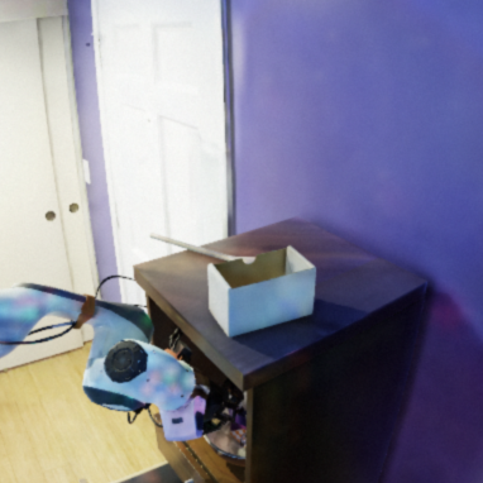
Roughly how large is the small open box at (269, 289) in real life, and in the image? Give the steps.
True size ≈ 16.5 cm
Endpoints: (208, 303), (314, 279)
Size in the image = √((314 − 208)² + (303 − 279)²) = 109 px
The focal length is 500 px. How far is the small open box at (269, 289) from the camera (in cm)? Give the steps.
Distance = focal length × true size ÷ size in the image = 500 × 16.5 ÷ 109 = 75.7 cm
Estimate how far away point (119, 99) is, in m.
1.980
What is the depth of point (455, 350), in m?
0.804
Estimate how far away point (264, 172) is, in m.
1.231
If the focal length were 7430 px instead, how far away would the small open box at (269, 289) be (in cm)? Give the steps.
Distance = focal length × true size ÷ size in the image = 7430 × 16.5 ÷ 109 = 1124.7 cm
